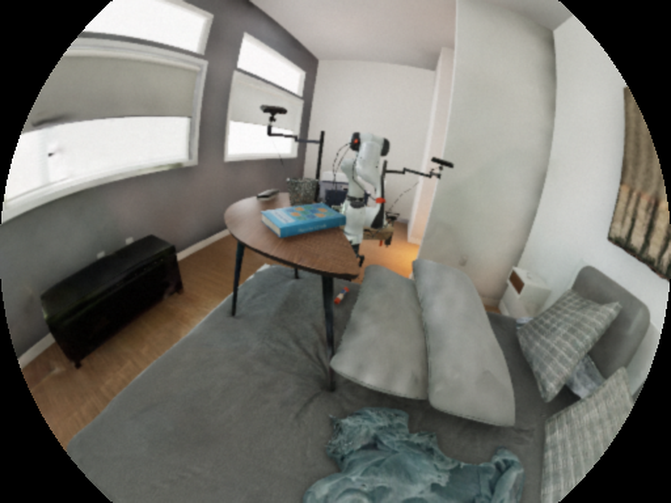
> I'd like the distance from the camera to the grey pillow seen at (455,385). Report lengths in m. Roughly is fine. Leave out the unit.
0.56
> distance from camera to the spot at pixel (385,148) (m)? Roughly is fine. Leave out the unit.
1.08
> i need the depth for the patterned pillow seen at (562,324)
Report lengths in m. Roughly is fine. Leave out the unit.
0.63
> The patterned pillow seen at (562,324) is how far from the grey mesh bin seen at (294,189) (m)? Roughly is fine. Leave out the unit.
1.30
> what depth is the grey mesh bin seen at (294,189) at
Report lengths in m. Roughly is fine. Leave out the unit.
0.86
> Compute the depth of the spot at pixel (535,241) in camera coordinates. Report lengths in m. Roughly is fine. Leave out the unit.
1.66
